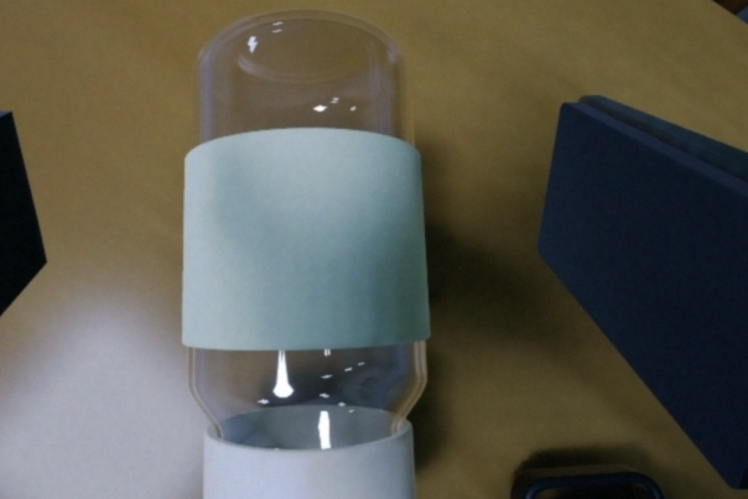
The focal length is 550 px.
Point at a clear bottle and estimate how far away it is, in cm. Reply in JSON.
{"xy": [279, 238], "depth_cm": 14.8}
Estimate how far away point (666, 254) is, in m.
0.065
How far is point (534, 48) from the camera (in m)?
0.243
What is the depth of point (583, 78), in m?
0.241
